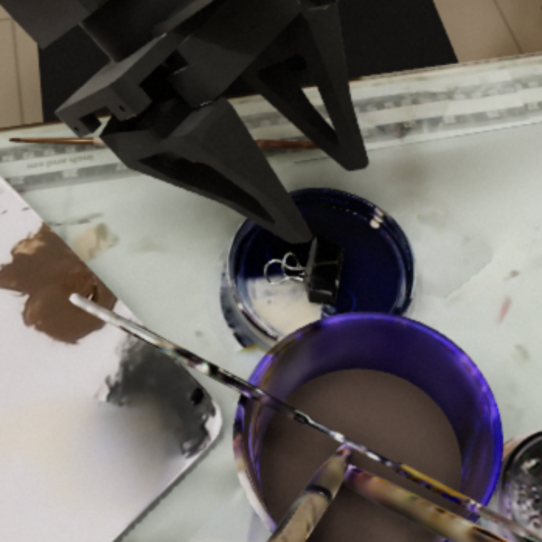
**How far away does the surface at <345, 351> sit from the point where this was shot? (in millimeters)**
316

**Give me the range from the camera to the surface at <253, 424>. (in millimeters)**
299

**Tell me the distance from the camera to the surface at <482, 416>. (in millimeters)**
284

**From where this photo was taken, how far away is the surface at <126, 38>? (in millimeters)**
301

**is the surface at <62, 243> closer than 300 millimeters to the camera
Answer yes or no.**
No

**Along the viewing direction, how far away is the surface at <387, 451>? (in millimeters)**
316

